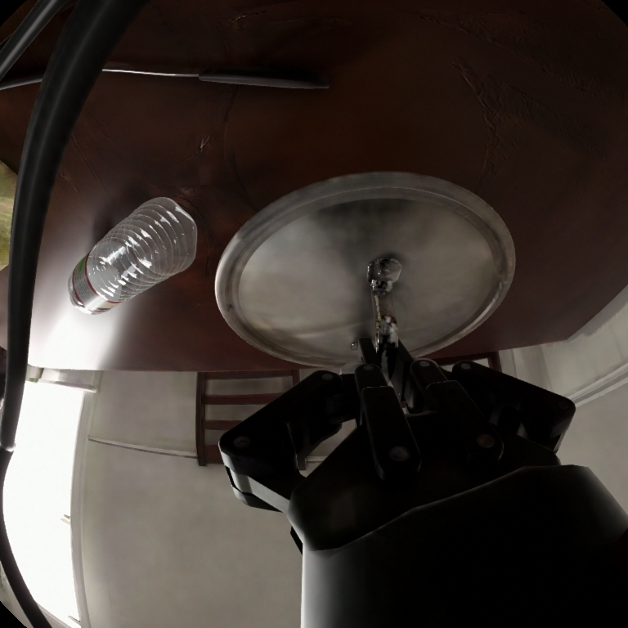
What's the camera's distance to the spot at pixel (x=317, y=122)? 16 centimetres
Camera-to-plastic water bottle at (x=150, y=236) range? 18 centimetres
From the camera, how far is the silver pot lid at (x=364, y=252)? 14 centimetres
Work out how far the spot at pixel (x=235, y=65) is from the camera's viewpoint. 13 centimetres
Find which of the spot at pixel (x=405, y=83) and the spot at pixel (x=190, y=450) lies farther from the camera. the spot at pixel (x=190, y=450)
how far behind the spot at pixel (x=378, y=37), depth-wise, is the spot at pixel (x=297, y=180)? 9 centimetres
